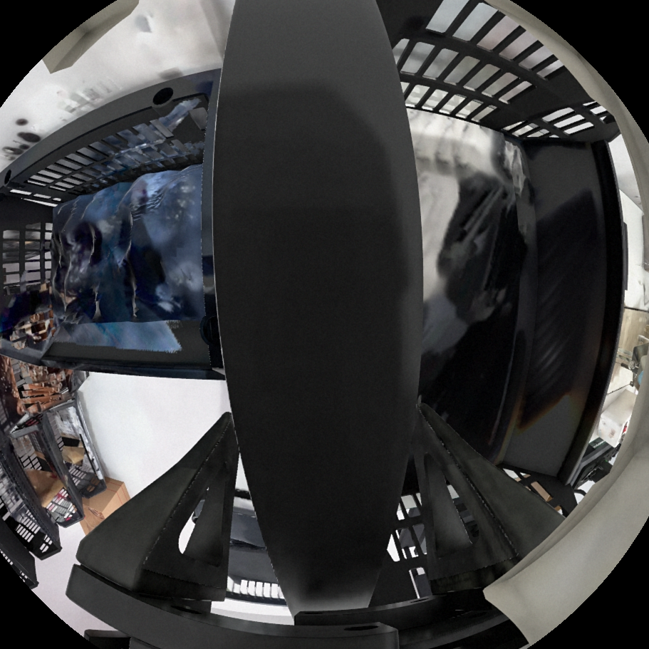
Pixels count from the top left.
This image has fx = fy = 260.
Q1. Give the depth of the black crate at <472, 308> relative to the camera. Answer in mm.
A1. 218

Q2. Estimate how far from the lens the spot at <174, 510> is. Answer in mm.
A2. 45

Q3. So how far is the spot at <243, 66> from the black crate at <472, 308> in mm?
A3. 244

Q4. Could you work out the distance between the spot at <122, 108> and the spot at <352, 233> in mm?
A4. 320

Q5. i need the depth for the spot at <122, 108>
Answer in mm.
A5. 150

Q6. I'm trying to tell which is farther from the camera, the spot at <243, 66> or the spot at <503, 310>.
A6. spot at <503, 310>

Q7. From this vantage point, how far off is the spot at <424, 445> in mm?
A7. 85

